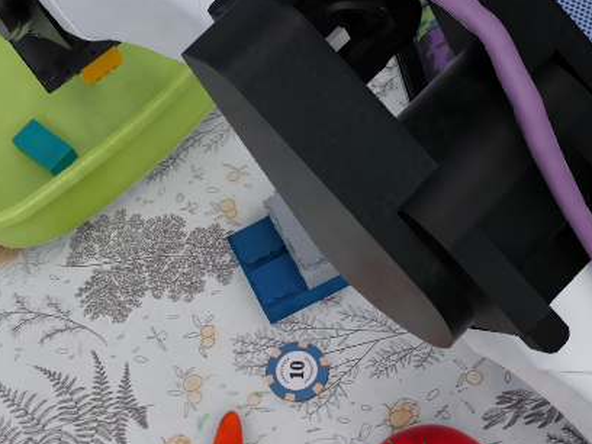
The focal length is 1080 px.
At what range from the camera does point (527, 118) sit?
0.314m

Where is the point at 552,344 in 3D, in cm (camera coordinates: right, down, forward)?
(7.5, 3.6, 34.2)

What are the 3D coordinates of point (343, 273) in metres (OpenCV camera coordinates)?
(0.015, 0.018, 0.380)

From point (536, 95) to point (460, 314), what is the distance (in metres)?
0.068

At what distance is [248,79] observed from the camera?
0.307 metres

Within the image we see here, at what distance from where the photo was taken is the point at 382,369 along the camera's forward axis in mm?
684

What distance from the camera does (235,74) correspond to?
0.306m

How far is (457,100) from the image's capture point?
345mm

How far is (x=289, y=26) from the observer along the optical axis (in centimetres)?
31.1

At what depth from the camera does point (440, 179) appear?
333mm

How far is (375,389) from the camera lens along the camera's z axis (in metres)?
0.678

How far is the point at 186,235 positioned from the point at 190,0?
41.9cm

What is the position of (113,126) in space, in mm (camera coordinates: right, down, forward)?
(-140, -73, 820)

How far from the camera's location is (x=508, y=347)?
14.04 inches
